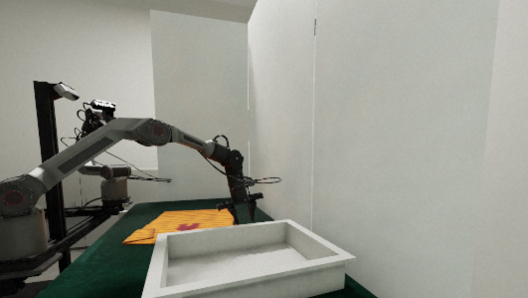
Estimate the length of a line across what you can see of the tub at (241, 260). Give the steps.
Physical span: about 36.7 cm
Edge pixels: (144, 288), (328, 241)
Apparent span = sqrt((328 - 144)^2 + (288 - 241)^2) = 190 px
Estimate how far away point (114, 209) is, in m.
1.005
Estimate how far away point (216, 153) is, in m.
0.721
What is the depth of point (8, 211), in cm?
42.0
